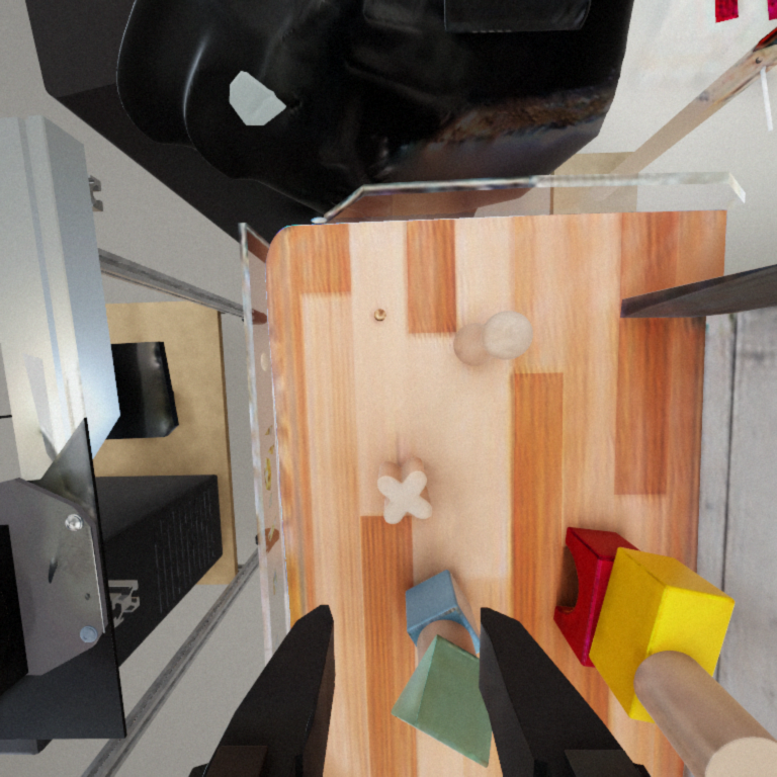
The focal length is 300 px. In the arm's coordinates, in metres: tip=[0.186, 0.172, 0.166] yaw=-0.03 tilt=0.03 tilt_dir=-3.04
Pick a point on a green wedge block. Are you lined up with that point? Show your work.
Green wedge block: pixel (446, 691)
Where the gripper would land: (402, 506)
Error right in the image ≈ 0.016 m
Error up in the image ≈ -0.039 m
Image right, in the arm's axes = (cos(yaw), sin(yaw)) = (cos(-0.03), sin(-0.03)) = (1.000, -0.030)
Image up, in the arm's axes = (-sin(yaw), cos(yaw)) = (0.030, 1.000)
Move = error right * image right + error up * image up = 0.016 * (1.000, -0.030) + (-0.039) * (0.030, 1.000) = (0.015, -0.039) m
Target = tip + move = (0.186, 0.172) + (0.015, -0.039) = (0.201, 0.133) m
Length of the move = sqrt(0.015^2 + (-0.039)^2) = 0.042 m
Lined up (within 0.02 m)? 0.042 >= 0.02, so no
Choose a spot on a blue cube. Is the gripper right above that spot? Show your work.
Blue cube: pixel (431, 607)
Where the gripper would land: (402, 506)
Error right in the image ≈ 0.016 m
Error up in the image ≈ -0.046 m
Image right, in the arm's axes = (cos(yaw), sin(yaw)) = (cos(-0.03), sin(-0.03)) = (1.000, -0.030)
Image up, in the arm's axes = (-sin(yaw), cos(yaw)) = (0.030, 1.000)
Move = error right * image right + error up * image up = 0.016 * (1.000, -0.030) + (-0.046) * (0.030, 1.000) = (0.015, -0.046) m
Target = tip + move = (0.186, 0.172) + (0.015, -0.046) = (0.201, 0.126) m
Length of the move = sqrt(0.015^2 + (-0.046)^2) = 0.048 m
Lined up (within 0.02 m)? 0.048 >= 0.02, so no
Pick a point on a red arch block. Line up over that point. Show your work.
Red arch block: pixel (580, 618)
Where the gripper would land: (402, 506)
Error right in the image ≈ 0.095 m
Error up in the image ≈ -0.049 m
Image right, in the arm's axes = (cos(yaw), sin(yaw)) = (cos(-0.03), sin(-0.03)) = (1.000, -0.030)
Image up, in the arm's axes = (-sin(yaw), cos(yaw)) = (0.030, 1.000)
Move = error right * image right + error up * image up = 0.095 * (1.000, -0.030) + (-0.049) * (0.030, 1.000) = (0.094, -0.052) m
Target = tip + move = (0.186, 0.172) + (0.094, -0.052) = (0.280, 0.120) m
Length of the move = sqrt(0.094^2 + (-0.052)^2) = 0.107 m
Already lined up (within 0.02 m)? 0.107 >= 0.02, so no
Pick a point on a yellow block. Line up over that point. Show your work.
Yellow block: pixel (681, 615)
Where the gripper would land: (402, 506)
Error right in the image ≈ 0.113 m
Error up in the image ≈ -0.017 m
Image right, in the arm's axes = (cos(yaw), sin(yaw)) = (cos(-0.03), sin(-0.03)) = (1.000, -0.030)
Image up, in the arm's axes = (-sin(yaw), cos(yaw)) = (0.030, 1.000)
Move = error right * image right + error up * image up = 0.113 * (1.000, -0.030) + (-0.017) * (0.030, 1.000) = (0.112, -0.020) m
Target = tip + move = (0.186, 0.172) + (0.112, -0.020) = (0.298, 0.152) m
Length of the move = sqrt(0.112^2 + (-0.020)^2) = 0.114 m
Already lined up (within 0.02 m)? 0.114 >= 0.02, so no
